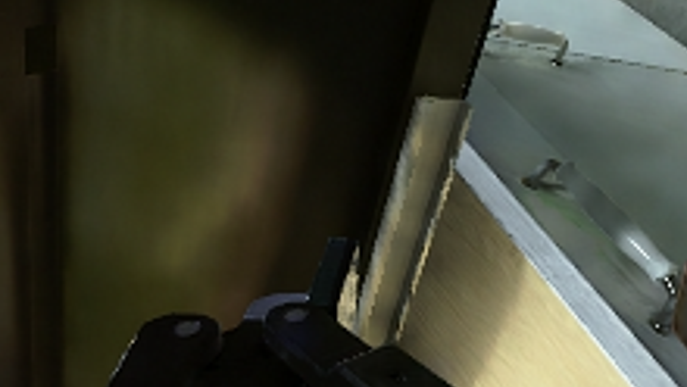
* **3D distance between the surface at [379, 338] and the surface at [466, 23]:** 15.9 centimetres.
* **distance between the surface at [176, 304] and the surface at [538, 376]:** 19.2 centimetres.
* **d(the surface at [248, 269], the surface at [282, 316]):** 14.7 centimetres.
